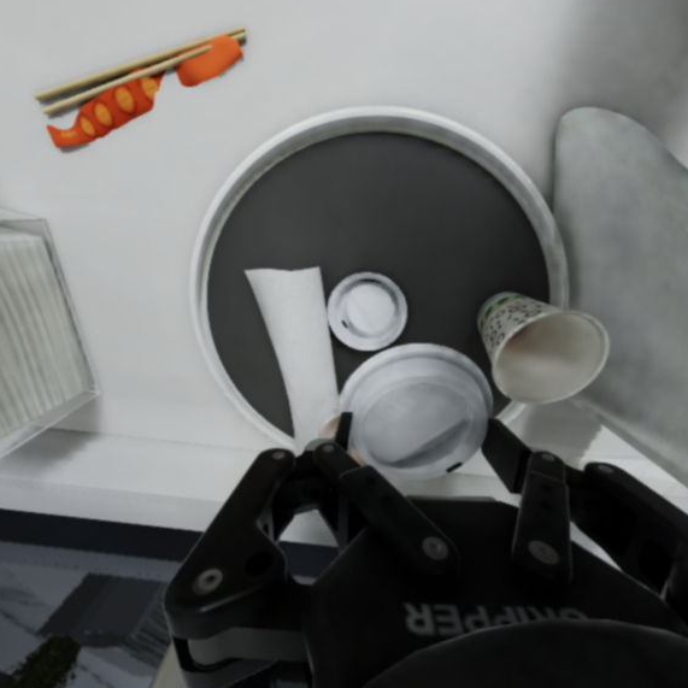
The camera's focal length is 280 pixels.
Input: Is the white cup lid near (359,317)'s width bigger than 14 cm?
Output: No
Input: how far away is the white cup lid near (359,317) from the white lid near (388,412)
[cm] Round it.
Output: 21
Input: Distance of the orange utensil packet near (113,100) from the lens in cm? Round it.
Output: 26
